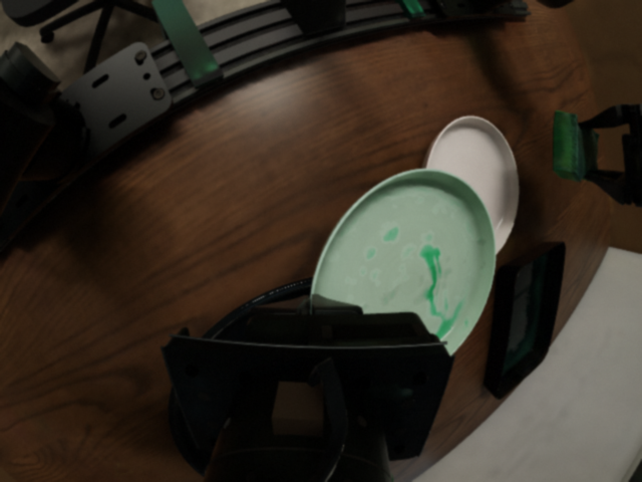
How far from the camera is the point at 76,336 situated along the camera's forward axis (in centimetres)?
20.3

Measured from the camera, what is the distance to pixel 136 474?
0.244 metres

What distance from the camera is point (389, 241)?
212mm

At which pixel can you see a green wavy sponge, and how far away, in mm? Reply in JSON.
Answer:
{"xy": [574, 156], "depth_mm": 203}

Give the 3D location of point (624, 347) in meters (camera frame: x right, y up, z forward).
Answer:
(0.733, -0.258, 0.382)

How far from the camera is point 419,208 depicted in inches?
8.50

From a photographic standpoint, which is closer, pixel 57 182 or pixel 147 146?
pixel 57 182

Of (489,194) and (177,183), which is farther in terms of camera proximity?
(489,194)

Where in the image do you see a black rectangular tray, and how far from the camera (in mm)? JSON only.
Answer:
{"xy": [522, 278], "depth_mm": 401}

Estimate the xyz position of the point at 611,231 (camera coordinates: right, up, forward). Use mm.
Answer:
(973, 32, 617)

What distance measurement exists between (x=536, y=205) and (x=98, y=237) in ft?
1.963

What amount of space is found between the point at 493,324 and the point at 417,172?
0.348 m

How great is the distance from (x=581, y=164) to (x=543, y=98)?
0.892ft

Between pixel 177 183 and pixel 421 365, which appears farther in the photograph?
pixel 177 183

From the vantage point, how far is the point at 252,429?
0.063m

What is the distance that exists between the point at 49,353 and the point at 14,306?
0.063 metres

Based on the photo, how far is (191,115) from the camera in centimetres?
21.2

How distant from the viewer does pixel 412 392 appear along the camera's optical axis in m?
0.089

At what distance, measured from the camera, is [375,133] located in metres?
0.272
